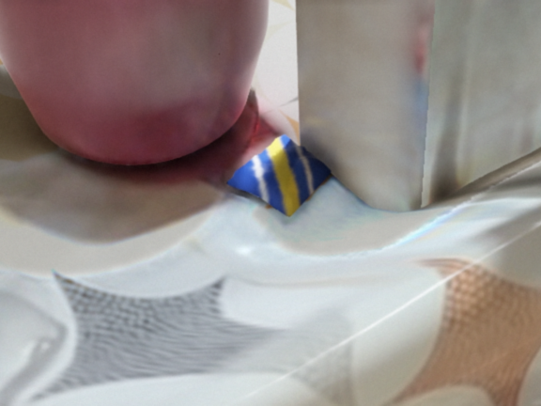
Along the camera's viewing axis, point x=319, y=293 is 0.34 m out.
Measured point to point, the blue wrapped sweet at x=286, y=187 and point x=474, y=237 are 0.11 m apart.
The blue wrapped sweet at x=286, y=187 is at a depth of 0.42 m.
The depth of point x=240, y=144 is 0.45 m.
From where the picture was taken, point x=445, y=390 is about 0.30 m away.
